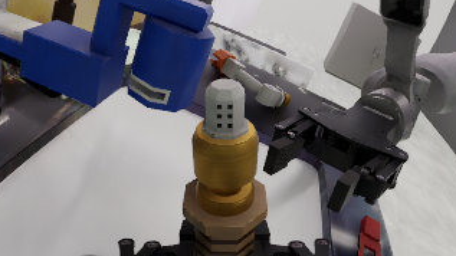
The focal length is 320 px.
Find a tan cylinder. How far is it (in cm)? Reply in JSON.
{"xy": [230, 212], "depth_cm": 11.9}
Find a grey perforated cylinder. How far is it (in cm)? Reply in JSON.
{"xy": [225, 102], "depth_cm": 10.2}
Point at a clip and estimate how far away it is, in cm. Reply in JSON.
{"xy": [371, 235], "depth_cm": 30.6}
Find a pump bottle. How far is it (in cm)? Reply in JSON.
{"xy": [66, 6], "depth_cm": 30.2}
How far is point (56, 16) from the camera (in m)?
0.305
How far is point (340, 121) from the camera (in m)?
0.229
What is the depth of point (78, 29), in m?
0.221
